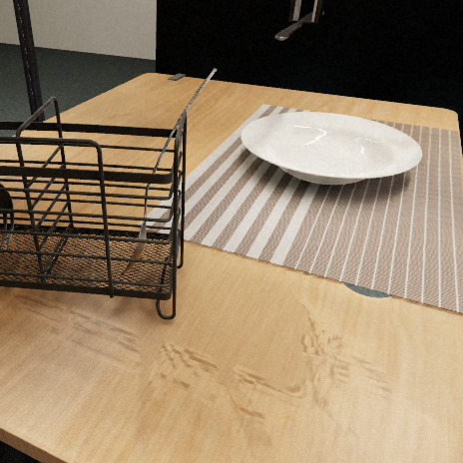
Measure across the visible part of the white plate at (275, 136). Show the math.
Actual size ≈ 20.4 cm
Edges: (242, 142), (422, 155)
Apparent size = √((422 - 242)² + (155 - 142)²) = 180 px
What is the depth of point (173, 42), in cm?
197.6
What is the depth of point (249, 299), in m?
0.380
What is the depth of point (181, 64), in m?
2.001
